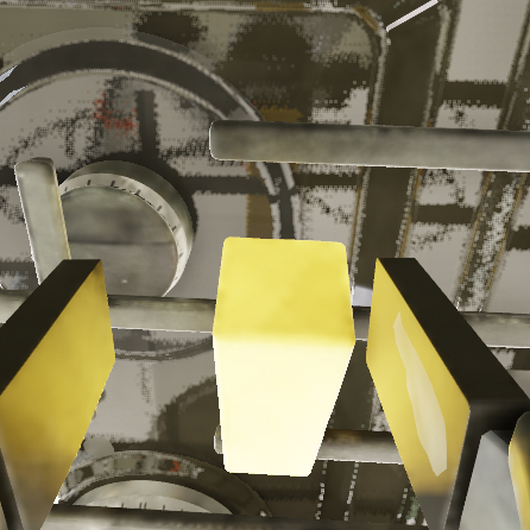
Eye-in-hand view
What's the straight-line gap from fingertip to the stove grate located at (449, 152)?
=> 0.060 m
How far is pixel (502, 317) displaced sideways from the gripper fingers?
=> 0.071 m right
In the photo, does pixel (515, 178) appear to the left of the hand? Yes or no?
=> no
With 0.1 m more along my pointing direction, would I still be short of pixel (515, 178)? Yes or no?
=> no
Pixel (515, 178): how far above or below the gripper axis, as the wrist camera sees it?
=> 0.009 m up
